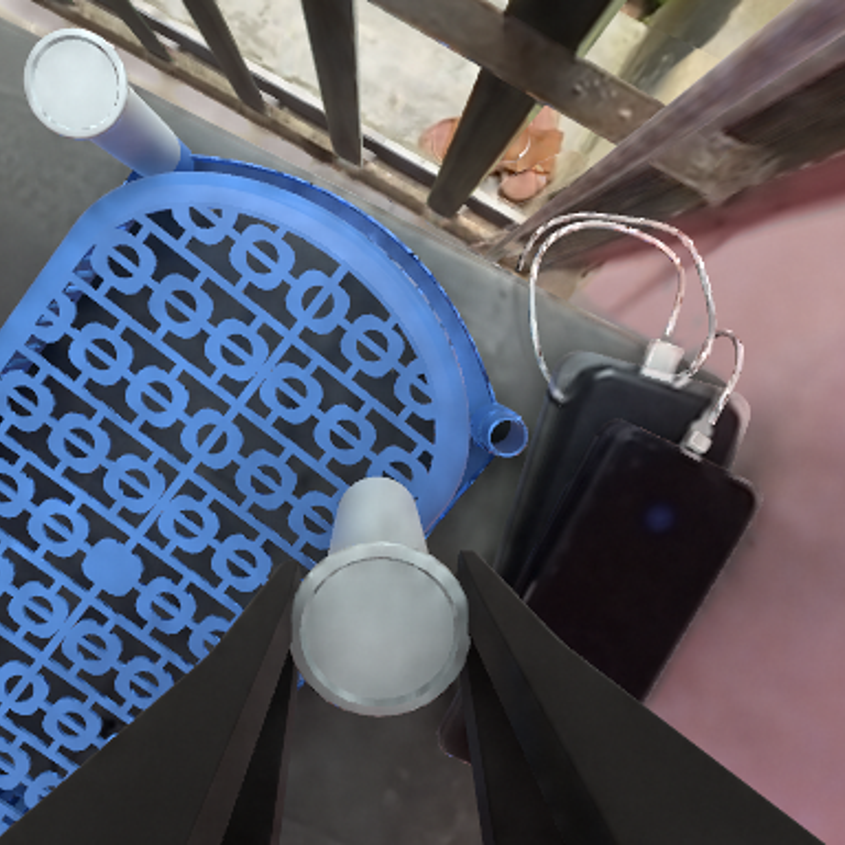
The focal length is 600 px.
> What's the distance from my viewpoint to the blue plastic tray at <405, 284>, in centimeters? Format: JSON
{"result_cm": 21.8}
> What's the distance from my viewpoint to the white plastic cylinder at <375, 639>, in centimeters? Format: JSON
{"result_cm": 10.1}
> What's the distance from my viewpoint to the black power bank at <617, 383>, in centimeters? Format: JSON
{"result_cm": 26.4}
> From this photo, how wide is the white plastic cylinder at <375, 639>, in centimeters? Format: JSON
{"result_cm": 2.9}
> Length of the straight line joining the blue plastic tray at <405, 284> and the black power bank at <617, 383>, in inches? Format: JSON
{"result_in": 4.4}
